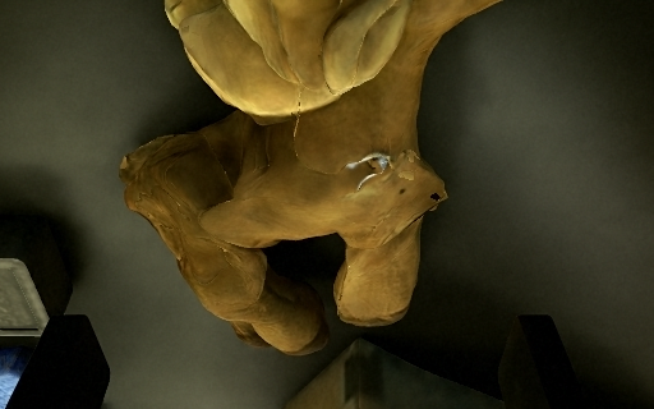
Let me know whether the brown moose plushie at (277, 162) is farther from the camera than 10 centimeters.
Yes.

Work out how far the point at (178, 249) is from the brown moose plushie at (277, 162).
As the crow flies, the point at (178, 249) to the brown moose plushie at (277, 162) is 6.9 centimeters.

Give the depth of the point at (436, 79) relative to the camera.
From the viewpoint of this photo, the point at (436, 79) is 21.3 centimeters away.

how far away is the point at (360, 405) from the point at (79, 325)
Measured in 3D, the distance from the point at (79, 325) to the point at (360, 405) is 19.4 centimeters.

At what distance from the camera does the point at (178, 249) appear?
The z-distance from the camera to the point at (178, 249) is 22.5 centimeters.

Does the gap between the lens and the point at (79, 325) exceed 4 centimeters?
Yes.

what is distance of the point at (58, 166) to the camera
The picture puts the point at (58, 166) at a depth of 23.5 centimeters.

